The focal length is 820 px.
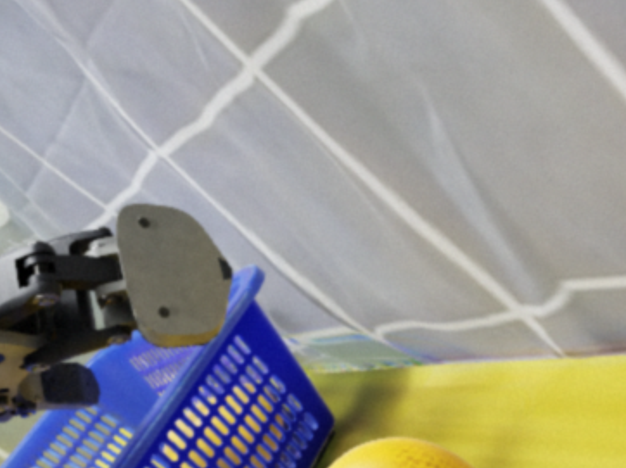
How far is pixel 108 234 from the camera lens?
34.2 cm

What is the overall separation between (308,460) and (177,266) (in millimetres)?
198

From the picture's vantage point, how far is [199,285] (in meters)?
0.34

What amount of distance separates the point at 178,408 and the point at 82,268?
0.461ft

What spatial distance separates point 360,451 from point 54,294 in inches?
5.02

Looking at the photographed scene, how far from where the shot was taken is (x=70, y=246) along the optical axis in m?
0.34

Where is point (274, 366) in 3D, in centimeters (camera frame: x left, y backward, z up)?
(2.2, -48.0, -7.8)

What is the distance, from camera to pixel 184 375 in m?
0.42

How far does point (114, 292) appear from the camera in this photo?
0.32 meters

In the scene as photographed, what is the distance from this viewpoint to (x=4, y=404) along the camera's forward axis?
1.166 feet

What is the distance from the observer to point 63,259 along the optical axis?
12.37 inches

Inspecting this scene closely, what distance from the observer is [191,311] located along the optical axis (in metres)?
0.33

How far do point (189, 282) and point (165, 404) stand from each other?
0.10 meters

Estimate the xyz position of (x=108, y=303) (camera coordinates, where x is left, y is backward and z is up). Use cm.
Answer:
(7.6, -32.1, -2.7)

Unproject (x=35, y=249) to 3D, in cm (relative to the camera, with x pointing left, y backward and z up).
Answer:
(9.9, -31.0, -0.6)

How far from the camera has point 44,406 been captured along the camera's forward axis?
0.41 m
